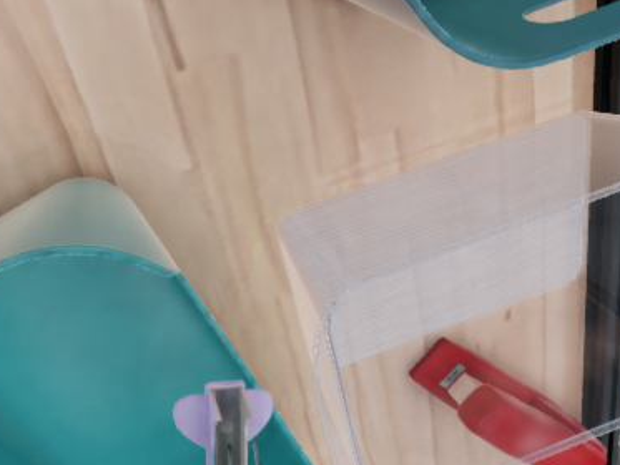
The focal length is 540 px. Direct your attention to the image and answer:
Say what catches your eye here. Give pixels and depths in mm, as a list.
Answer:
- purple staple remover (225,432): 157 mm

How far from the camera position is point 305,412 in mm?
400

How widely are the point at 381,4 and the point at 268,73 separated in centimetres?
9.5

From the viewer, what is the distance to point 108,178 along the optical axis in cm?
27.6

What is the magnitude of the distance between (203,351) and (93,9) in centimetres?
21.3

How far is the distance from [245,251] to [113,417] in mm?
142

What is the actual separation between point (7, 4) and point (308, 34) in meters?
0.148

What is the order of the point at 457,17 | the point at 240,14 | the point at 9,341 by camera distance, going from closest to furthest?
the point at 457,17, the point at 240,14, the point at 9,341

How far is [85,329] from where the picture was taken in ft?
1.004

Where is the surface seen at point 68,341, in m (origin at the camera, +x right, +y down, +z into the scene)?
(-0.145, 0.065, 0.305)

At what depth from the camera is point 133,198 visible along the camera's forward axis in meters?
0.285

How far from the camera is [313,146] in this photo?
0.312 metres

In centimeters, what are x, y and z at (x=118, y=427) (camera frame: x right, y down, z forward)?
(-12.8, 12.9, 34.5)

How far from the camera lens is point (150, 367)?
0.334m

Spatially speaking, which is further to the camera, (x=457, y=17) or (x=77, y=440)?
(x=77, y=440)

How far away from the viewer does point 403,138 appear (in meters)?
0.332

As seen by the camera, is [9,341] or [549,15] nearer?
[9,341]

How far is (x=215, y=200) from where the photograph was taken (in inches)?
11.96
